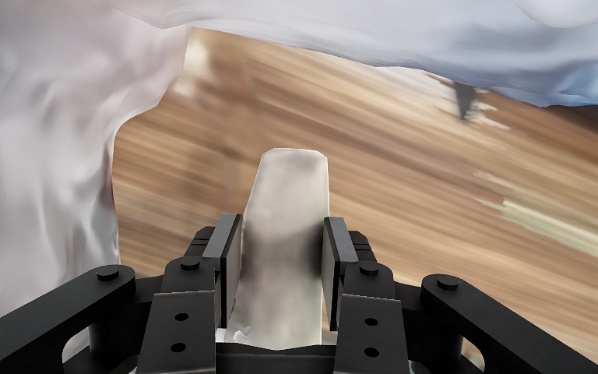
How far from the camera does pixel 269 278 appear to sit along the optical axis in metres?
0.15

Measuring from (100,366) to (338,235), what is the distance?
2.84 inches

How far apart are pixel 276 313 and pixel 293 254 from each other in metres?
0.02

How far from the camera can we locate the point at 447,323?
0.332 ft

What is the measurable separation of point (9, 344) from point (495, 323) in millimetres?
94

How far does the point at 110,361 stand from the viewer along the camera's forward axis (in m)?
0.11

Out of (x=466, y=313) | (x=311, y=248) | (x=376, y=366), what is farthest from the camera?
(x=311, y=248)

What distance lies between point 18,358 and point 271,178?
0.09 meters

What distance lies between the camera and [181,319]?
0.09 metres

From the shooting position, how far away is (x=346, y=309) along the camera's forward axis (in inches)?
3.46

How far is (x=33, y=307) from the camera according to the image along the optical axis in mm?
93

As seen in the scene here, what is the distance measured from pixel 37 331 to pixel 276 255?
76 mm

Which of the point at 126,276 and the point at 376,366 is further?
the point at 126,276

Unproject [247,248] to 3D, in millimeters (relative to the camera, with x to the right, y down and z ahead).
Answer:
(-17, 21, 151)

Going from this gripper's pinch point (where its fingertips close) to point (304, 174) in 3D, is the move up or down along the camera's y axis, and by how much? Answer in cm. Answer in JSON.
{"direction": "up", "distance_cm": 2.5}

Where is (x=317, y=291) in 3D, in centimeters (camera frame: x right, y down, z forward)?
(0.6, 3.6, 15.7)

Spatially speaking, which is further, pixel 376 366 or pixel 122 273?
pixel 122 273

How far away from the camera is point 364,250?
0.14 m

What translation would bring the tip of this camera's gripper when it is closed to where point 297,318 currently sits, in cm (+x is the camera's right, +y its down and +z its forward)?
(0.5, 2.4, 0.0)

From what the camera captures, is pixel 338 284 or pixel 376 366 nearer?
pixel 376 366

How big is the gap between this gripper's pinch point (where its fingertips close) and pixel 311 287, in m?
0.02

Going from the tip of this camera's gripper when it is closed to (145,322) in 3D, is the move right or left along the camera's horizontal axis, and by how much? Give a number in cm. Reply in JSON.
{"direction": "left", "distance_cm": 3.1}

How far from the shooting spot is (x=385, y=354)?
0.07 meters

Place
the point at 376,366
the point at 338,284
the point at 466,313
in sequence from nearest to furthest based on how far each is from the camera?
the point at 376,366
the point at 466,313
the point at 338,284

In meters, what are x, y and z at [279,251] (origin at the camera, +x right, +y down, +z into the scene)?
(-0.006, 0.021, 0.149)

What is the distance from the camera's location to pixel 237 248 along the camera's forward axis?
143mm
